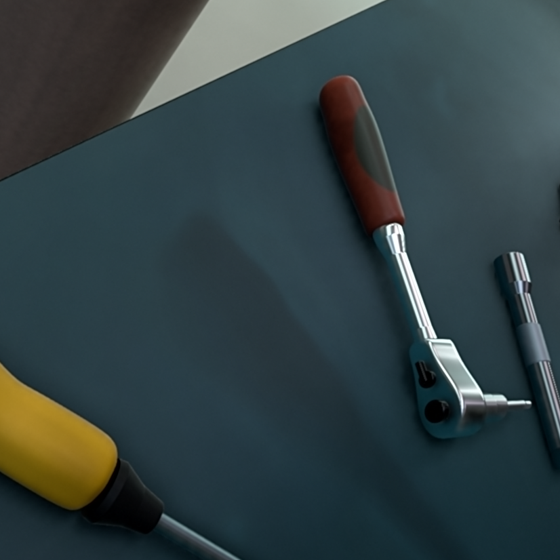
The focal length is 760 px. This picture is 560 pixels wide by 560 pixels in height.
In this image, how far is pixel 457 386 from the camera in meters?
0.34

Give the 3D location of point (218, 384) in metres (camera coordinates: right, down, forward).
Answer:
(-0.024, 0.041, 0.300)

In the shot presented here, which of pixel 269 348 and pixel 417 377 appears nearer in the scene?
pixel 269 348

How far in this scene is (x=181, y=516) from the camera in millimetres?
264

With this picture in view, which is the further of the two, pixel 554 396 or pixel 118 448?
pixel 554 396

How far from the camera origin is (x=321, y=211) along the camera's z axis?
15.19 inches

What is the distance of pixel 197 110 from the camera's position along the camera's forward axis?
0.37 meters

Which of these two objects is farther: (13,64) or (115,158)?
(13,64)

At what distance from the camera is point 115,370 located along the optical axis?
0.28 metres

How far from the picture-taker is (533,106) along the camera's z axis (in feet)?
1.94

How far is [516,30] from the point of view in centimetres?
64.5

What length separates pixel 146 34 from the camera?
442mm

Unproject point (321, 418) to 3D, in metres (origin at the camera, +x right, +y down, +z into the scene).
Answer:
(0.017, 0.058, 0.321)

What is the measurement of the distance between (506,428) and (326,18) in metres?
1.82

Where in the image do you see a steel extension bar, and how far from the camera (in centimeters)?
[554,432], 39.2 centimeters

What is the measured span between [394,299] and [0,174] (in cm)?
29.7

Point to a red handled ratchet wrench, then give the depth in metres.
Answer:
[361, 153], 0.391 metres

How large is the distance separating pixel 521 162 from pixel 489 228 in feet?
0.30

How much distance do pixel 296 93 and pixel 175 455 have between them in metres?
0.23
